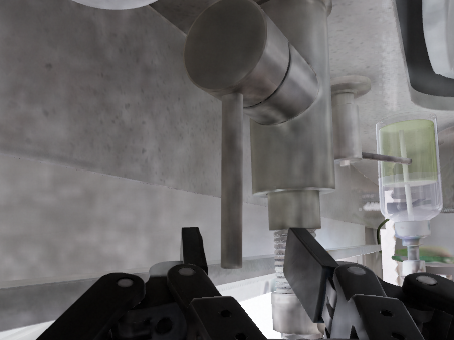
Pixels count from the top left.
Lining the jaws up with the spot at (32, 162) requires a translation of 3.4 inches to the left and 1.3 inches up.
In the wrist camera image, the vertical offset of the faucet near (301, 129) from the gripper's pointing line is 1.5 inches up.
With respect to the fingers, the clear soap dispenser near (417, 183) is located on the right.
